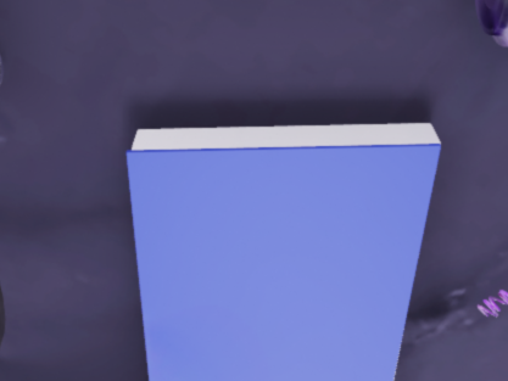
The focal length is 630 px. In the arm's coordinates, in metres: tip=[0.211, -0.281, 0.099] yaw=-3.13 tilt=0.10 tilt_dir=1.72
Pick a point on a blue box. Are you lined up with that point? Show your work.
Blue box: at (246, 293)
Going straight down, the gripper lands at: (274, 192)
Offset right in the image: about -0.005 m
Offset up in the image: about -0.028 m
Image right, in the arm's axes = (cos(yaw), sin(yaw)) = (cos(-3.13), sin(-3.13)) = (-1.000, -0.012)
Image up, in the arm's axes = (-sin(yaw), cos(yaw)) = (0.012, -1.000)
Move = offset right * image right + offset up * image up = -0.005 * (-1.000, -0.012) + (-0.028) * (0.012, -1.000) = (0.005, 0.028) m
New position = tip + move = (0.211, -0.281) + (0.005, 0.028) = (0.216, -0.253) m
Length of the move = sqrt(0.005^2 + 0.028^2) = 0.028 m
Lined up (within 0.02 m)? 0.028 >= 0.02, so no
